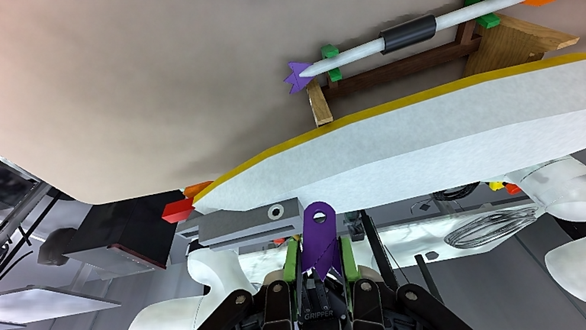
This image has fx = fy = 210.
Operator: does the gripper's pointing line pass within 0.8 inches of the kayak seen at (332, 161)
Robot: No
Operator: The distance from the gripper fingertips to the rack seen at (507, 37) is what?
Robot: 12.0 inches
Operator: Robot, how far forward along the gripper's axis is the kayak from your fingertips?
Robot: 3.3 inches
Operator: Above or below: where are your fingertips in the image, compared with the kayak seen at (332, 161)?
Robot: Below
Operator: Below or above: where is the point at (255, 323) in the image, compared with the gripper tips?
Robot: Below
